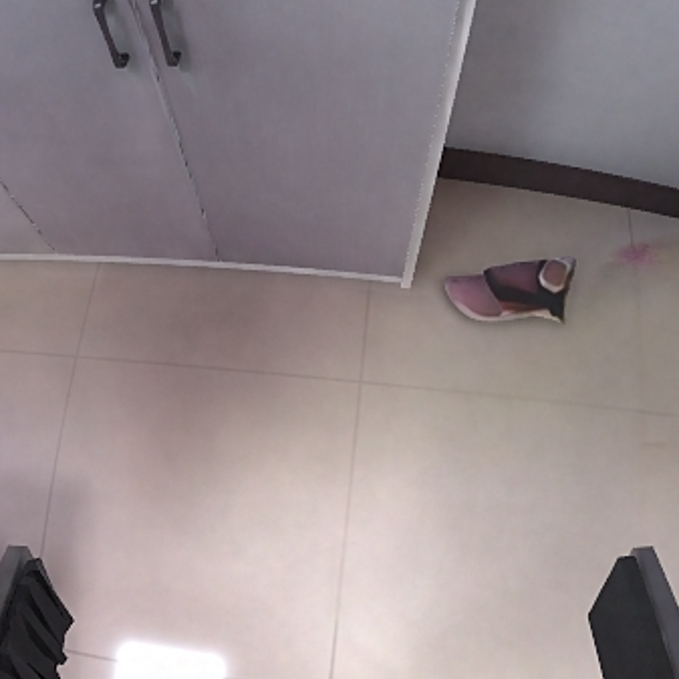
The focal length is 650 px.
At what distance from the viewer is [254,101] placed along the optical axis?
2.684ft

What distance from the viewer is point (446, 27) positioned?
0.664 meters

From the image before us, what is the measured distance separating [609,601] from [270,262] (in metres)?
1.185

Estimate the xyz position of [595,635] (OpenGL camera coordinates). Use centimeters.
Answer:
(4.6, -5.2, -10.1)

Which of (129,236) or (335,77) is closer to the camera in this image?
(335,77)

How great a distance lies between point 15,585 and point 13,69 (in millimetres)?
873

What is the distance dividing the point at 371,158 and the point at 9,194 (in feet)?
2.159

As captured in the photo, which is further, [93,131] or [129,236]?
[129,236]

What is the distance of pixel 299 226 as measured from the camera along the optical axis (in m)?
1.114

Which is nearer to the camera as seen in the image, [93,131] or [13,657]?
[13,657]

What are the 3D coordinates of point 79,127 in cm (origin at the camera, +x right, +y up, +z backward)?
(-38.3, 32.3, -88.0)

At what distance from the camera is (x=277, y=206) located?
41.71 inches

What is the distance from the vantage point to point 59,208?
43.36 inches

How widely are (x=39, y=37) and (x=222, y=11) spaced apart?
9.65 inches

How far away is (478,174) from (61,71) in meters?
0.925

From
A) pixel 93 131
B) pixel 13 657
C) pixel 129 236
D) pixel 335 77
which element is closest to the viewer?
pixel 13 657

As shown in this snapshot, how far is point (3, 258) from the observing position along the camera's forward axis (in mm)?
1361

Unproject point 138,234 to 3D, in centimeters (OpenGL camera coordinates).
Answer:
(-38.0, 20.5, -118.2)

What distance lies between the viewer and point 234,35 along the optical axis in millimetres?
705

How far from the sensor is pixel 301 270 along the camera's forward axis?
1329 millimetres

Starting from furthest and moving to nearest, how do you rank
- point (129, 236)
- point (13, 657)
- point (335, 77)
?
point (129, 236) > point (335, 77) > point (13, 657)

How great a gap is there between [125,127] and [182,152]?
0.096 meters

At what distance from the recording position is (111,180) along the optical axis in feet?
3.319
